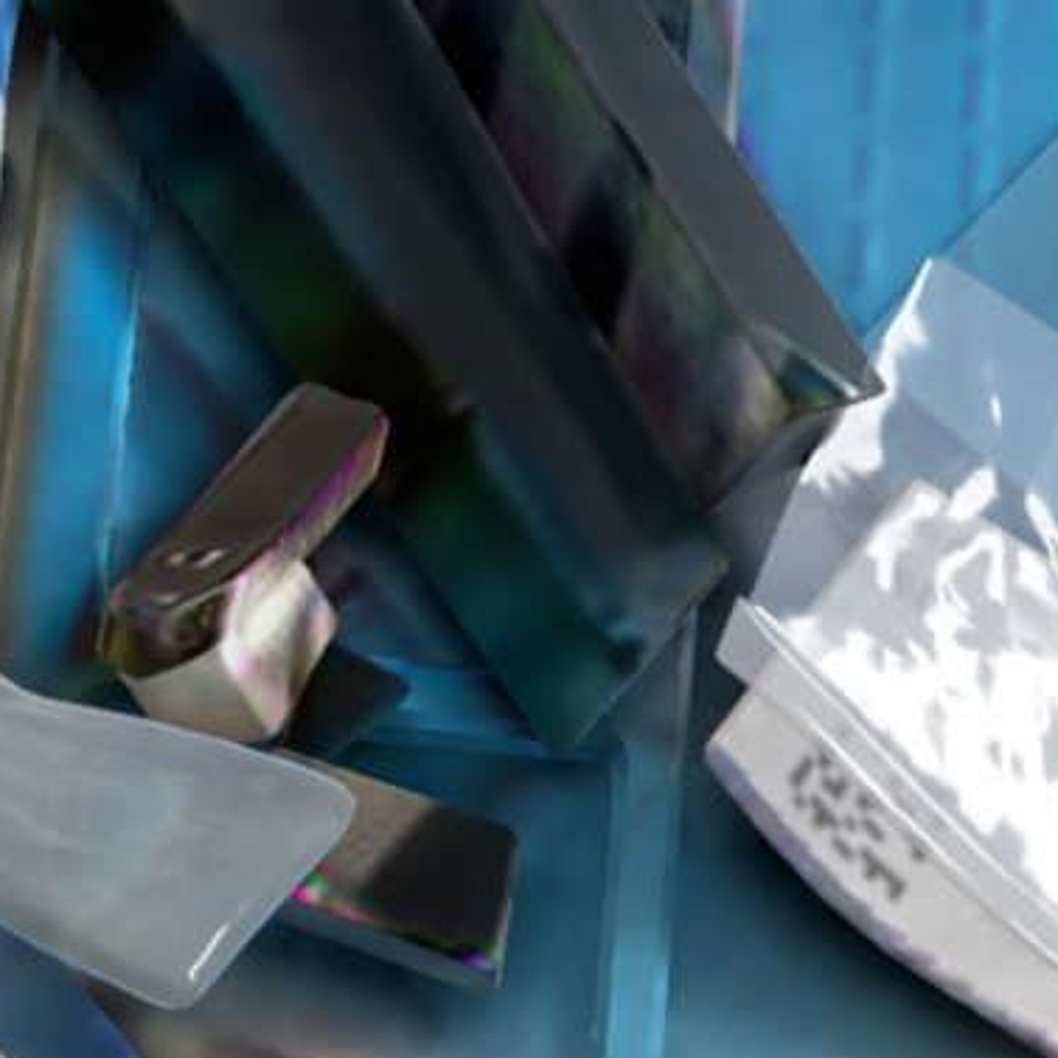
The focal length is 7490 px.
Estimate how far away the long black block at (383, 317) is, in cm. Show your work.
Physical size: about 2.1 cm
Endpoints: (296, 378), (532, 214)
Size in pixels = sqrt((532 - 296)^2 + (378 - 214)^2) = 287 px
Depth = focal length * physical size / size in pixels = 7490 * 2.1 / 287 = 54.8 cm
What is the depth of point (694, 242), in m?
0.534
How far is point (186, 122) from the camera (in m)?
0.553
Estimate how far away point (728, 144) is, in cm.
54.4
